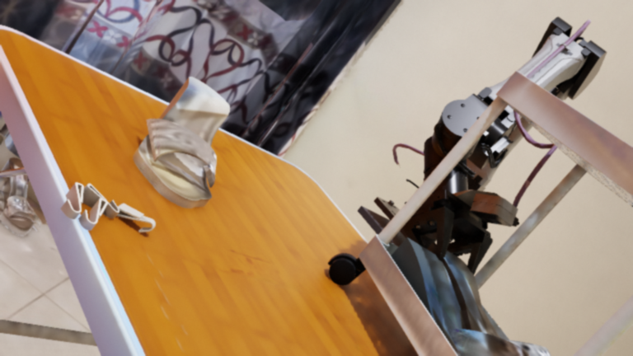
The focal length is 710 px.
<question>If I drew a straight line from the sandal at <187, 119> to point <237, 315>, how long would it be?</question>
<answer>about 301 mm</answer>
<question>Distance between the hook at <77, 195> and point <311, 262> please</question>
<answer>about 357 mm</answer>
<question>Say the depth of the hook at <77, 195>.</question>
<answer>about 576 mm</answer>
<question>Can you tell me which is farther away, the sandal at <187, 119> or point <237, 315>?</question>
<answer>the sandal at <187, 119></answer>
